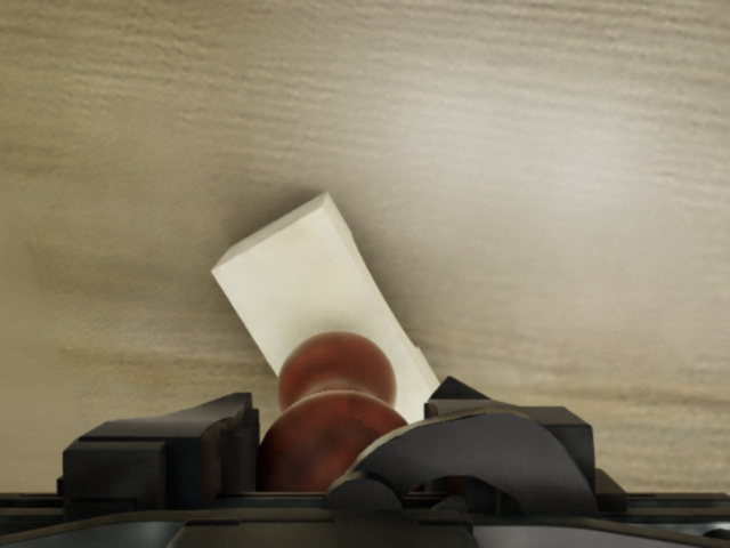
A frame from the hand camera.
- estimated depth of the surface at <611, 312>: 214 mm
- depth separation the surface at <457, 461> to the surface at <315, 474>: 38 mm
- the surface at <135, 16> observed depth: 196 mm
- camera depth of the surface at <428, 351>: 216 mm
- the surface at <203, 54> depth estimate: 199 mm
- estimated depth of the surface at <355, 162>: 205 mm
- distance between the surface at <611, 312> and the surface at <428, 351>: 50 mm
